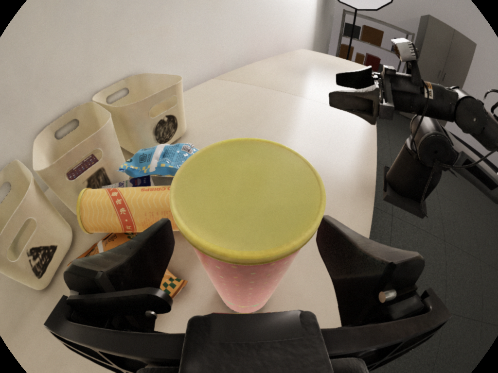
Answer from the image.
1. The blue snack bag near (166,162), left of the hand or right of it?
Left
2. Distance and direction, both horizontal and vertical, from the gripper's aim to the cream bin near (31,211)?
31cm left and 2cm down
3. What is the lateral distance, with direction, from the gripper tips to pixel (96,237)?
26cm left
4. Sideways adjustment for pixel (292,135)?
13cm right
